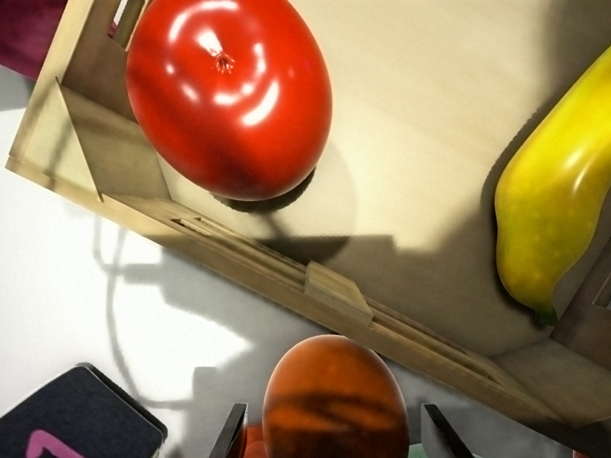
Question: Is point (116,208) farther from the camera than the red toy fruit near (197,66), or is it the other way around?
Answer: As for point (116,208) and the red toy fruit near (197,66), the farther away is point (116,208).

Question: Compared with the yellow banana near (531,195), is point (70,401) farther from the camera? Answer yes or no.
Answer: Yes

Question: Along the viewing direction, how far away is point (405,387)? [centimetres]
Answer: The camera sees point (405,387) at a depth of 15.2 cm.

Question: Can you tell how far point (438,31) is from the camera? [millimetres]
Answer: The z-distance from the camera to point (438,31) is 129 mm.

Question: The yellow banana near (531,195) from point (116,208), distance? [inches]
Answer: The yellow banana near (531,195) and point (116,208) sit about 7.5 in from each other.

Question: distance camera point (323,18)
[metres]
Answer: Looking through the camera, point (323,18) is about 0.131 m away.

